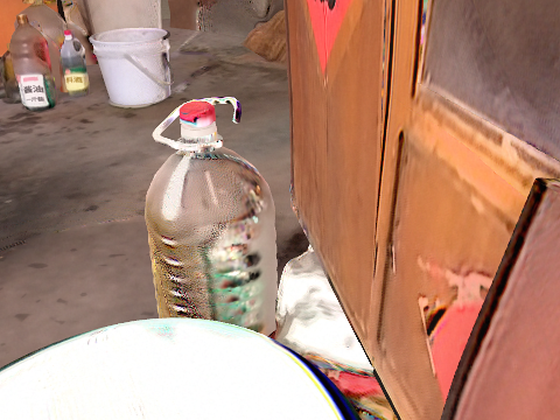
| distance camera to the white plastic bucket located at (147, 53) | 177 cm |
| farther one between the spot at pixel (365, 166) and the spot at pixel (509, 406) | The spot at pixel (365, 166) |
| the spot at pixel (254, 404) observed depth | 58 cm |
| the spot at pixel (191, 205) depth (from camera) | 68 cm |
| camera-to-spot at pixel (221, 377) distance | 59 cm |
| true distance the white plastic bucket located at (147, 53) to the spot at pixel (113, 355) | 136 cm |
